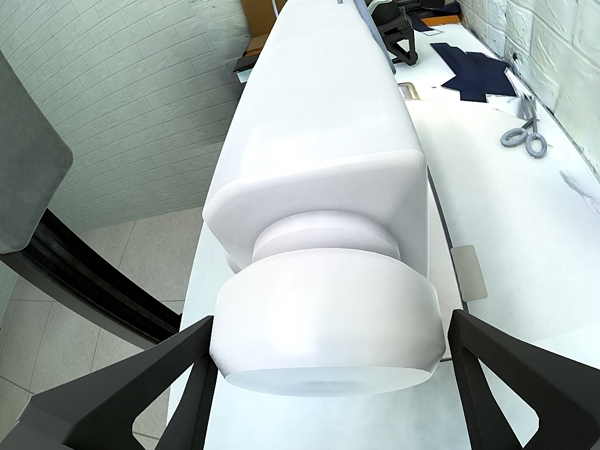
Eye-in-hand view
> What's the camera depth reading for the white sewing machine at column 320, row 147?
[a] 11.2 in [b] 3.9 in [c] 6.6 in [d] 19.2 in
b
> Camera-to-scissors at column 529, row 111 range?
[a] 14.5 in [b] 24.5 in
a
> Find out if the spot at column 383, row 316 is farther than 1 in from the camera
[a] Yes [b] No
a
> Checking: how far is the spot at column 346, row 265 from my camera right now?
[a] 1.9 in [b] 3.2 in
b
> how far away is the spot at column 386, row 165 from the camera in this shot
[a] 3.6 in [b] 1.6 in
a
